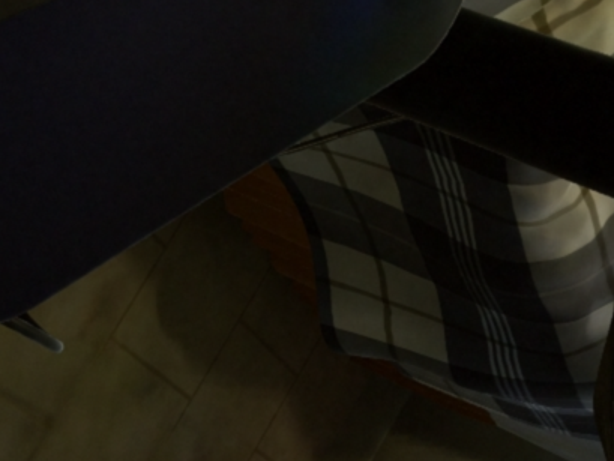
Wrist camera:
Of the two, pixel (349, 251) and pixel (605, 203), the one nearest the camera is pixel (605, 203).
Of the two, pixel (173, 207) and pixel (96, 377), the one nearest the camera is pixel (173, 207).
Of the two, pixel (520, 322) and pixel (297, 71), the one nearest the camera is pixel (297, 71).
